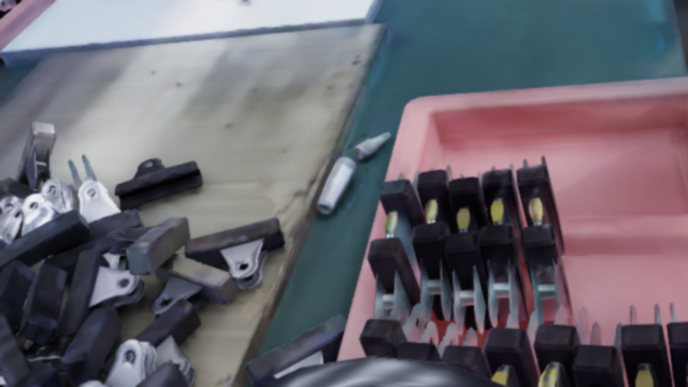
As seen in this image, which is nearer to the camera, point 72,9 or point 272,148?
point 272,148

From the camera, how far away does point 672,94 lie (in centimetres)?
51.4

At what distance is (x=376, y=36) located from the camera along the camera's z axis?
71.5 centimetres

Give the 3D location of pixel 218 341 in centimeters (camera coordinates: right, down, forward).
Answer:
(-7.1, 8.4, 44.6)

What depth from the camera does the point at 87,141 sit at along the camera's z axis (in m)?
0.67

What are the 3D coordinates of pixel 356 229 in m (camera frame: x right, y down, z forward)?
(0.008, 0.024, 0.523)

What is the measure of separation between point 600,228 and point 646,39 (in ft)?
0.82

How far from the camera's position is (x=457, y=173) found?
0.54 meters

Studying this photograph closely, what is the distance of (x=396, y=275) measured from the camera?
39.9 centimetres

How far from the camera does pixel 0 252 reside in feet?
1.66

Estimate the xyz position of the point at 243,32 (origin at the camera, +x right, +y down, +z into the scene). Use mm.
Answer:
(-101, -161, 788)

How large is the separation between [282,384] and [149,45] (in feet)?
2.49

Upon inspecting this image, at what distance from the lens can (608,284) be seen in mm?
433

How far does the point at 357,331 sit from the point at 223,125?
29.1 centimetres

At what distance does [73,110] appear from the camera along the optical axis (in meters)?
0.72

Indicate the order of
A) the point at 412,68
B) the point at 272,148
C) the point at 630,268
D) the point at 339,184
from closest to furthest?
the point at 630,268 < the point at 339,184 < the point at 272,148 < the point at 412,68

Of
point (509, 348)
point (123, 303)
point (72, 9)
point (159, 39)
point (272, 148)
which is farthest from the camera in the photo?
point (72, 9)

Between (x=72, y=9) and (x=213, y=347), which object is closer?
(x=213, y=347)

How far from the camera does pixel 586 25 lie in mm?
678

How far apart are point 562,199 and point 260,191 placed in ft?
0.67

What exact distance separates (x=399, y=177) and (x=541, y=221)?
0.10 metres

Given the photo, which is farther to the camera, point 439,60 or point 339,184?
point 439,60

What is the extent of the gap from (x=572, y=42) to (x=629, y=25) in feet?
0.17
